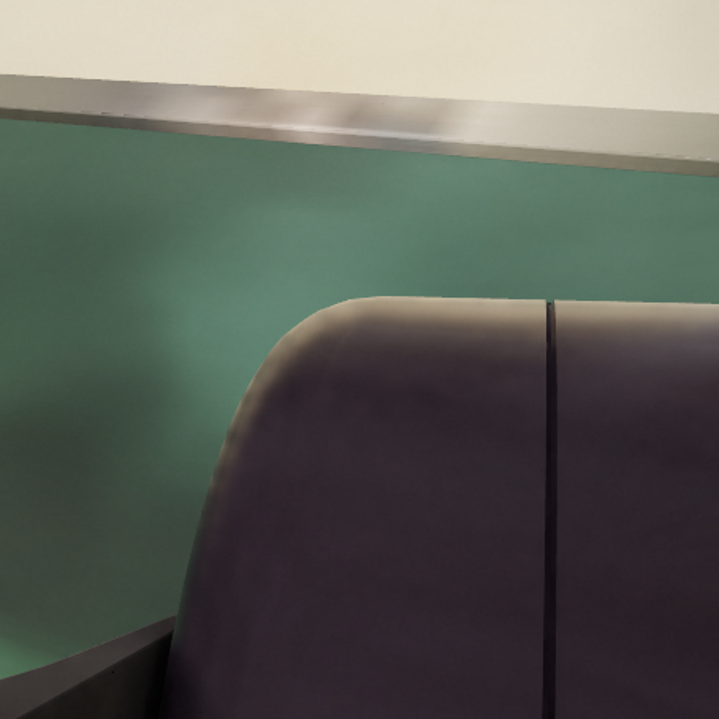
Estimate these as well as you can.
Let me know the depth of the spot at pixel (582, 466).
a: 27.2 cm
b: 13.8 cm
b: 13.8 cm
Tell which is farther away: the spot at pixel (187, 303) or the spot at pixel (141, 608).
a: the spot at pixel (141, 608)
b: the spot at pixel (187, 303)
b: the spot at pixel (187, 303)
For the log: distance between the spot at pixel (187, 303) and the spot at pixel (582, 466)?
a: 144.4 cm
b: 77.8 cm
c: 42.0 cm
c: 42.0 cm
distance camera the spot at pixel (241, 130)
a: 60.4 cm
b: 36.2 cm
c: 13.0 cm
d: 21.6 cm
a: 60.4 cm
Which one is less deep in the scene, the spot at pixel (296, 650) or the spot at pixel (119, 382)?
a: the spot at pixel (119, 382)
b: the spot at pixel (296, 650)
b: the spot at pixel (296, 650)
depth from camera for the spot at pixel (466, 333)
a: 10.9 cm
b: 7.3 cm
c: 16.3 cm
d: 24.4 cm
c: 16.3 cm
